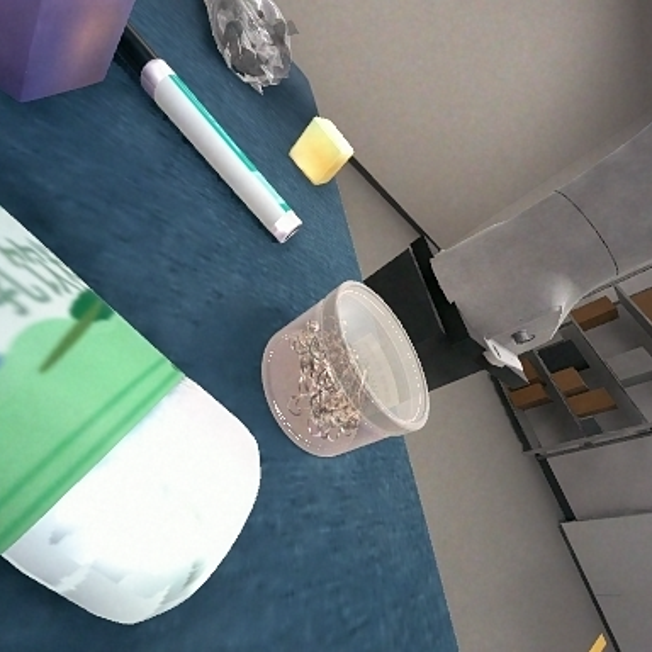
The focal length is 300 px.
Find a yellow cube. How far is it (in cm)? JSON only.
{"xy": [311, 146], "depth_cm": 24.1}
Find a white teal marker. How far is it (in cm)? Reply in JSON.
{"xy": [185, 111], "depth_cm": 14.6}
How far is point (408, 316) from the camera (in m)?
0.37
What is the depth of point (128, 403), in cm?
4.6
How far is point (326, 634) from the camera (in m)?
0.09
